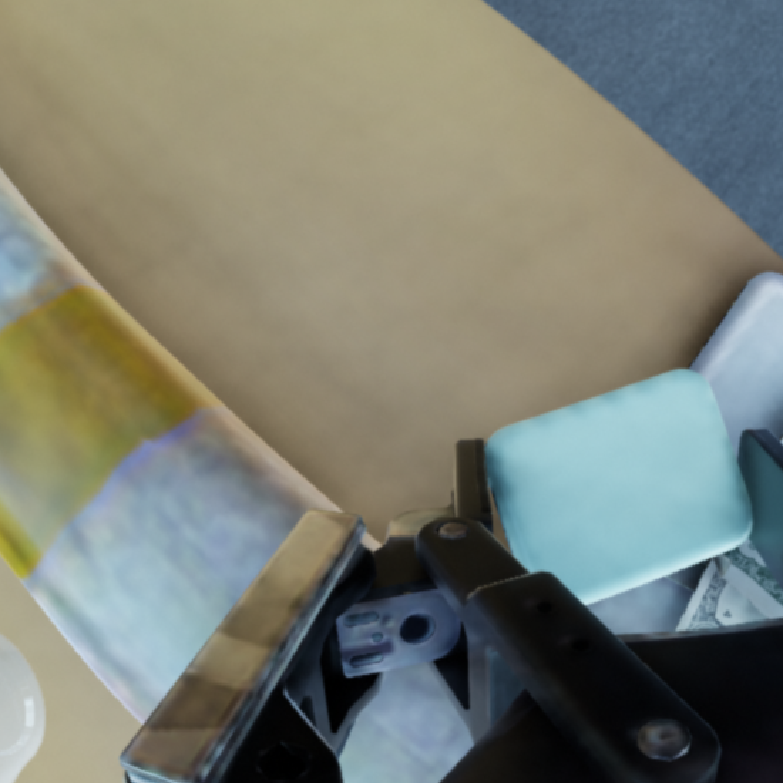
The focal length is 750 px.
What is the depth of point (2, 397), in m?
0.15
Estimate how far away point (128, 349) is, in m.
0.16
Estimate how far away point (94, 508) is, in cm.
14.4
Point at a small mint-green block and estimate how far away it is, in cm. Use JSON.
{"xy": [649, 464], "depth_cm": 15.5}
